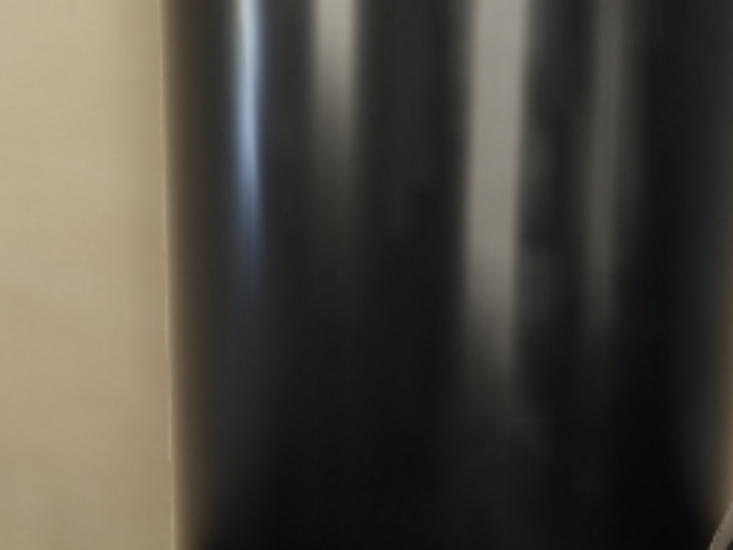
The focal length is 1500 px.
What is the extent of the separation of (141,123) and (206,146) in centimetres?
6.0

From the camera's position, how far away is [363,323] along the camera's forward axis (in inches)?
5.43

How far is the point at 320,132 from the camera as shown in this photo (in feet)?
0.446

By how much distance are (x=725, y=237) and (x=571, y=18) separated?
3.0cm

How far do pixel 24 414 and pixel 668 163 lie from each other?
11.3 cm

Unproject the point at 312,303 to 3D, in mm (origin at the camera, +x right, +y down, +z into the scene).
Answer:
(-5, 3, 140)

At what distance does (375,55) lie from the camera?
0.434 ft

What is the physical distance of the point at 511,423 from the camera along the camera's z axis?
0.138 meters

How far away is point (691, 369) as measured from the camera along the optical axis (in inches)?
5.73

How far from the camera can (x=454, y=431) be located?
0.454ft

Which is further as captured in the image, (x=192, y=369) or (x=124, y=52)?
(x=124, y=52)

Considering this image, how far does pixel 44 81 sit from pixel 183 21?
6.3 cm

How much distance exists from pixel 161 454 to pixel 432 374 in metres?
0.085

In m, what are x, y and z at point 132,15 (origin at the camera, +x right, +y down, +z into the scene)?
(-0.031, -0.034, 0.200)

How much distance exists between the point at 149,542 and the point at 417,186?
4.00 inches

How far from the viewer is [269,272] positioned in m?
0.142

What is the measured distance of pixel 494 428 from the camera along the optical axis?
0.454 ft

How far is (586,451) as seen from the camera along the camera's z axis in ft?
0.461

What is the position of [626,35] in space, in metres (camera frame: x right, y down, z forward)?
(0.023, -0.021, 0.133)
